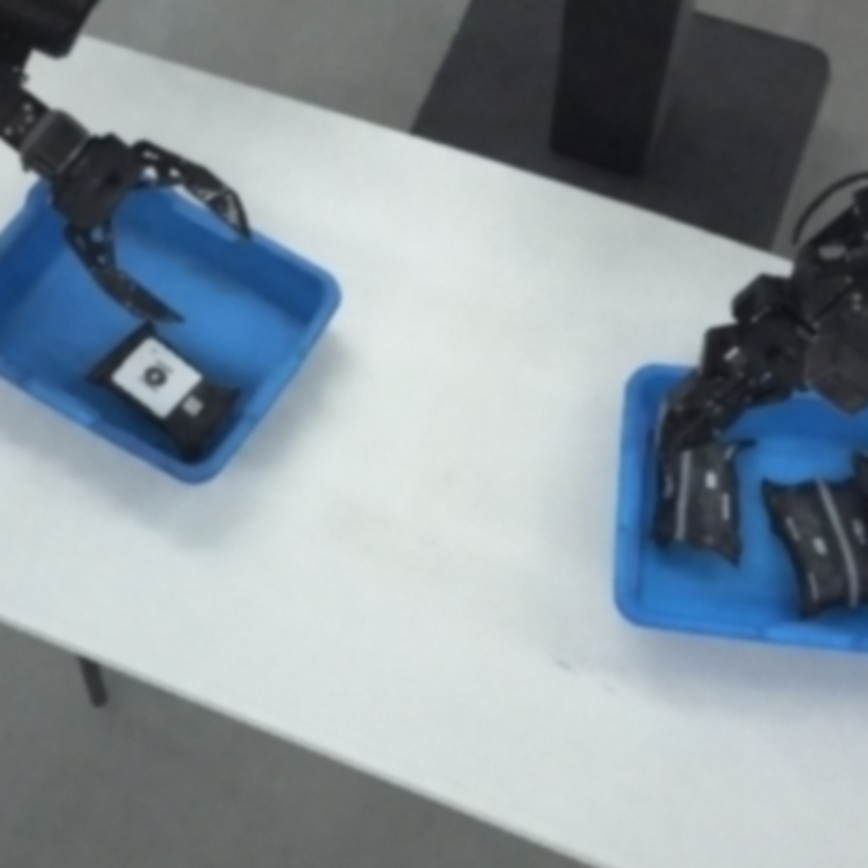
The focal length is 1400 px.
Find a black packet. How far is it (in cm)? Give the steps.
Position in the image: (706, 518)
Edge pixels: (656, 491), (739, 503)
Span in pixels = √((739 − 656)² + (503 − 491)²) = 84 px
True span ≈ 7.4 cm
Depth = focal length × true span / span in pixels = 1400 × 7.4 / 84 = 123.3 cm
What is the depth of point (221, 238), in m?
1.341
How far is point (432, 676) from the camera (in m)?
1.210
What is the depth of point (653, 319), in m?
1.359
